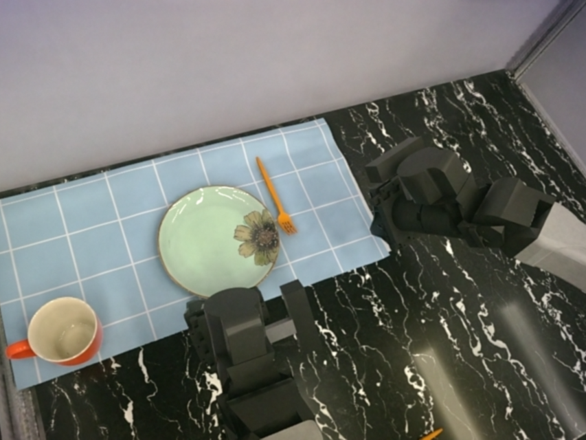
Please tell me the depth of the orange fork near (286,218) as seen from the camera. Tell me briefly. The depth of the orange fork near (286,218) is 82.0 cm.
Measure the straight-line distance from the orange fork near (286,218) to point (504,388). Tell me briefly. The distance of the orange fork near (286,218) from point (504,388) is about 45.9 cm.
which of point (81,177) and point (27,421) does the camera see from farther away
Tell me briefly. Out of point (81,177) and point (27,421), the one further from the camera is point (81,177).
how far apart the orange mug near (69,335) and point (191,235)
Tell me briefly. The straight-line distance between the orange mug near (69,335) and point (191,235) is 23.5 cm.
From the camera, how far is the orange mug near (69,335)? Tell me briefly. The camera is separated from the orange mug near (69,335) by 66.5 cm.
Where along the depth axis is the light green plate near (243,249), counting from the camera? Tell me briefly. The camera sees the light green plate near (243,249) at a depth of 77.4 cm.
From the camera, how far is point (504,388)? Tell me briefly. Looking through the camera, point (504,388) is about 77.8 cm away.
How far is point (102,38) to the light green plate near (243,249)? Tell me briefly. The light green plate near (243,249) lies at a distance from point (102,38) of about 37.7 cm.
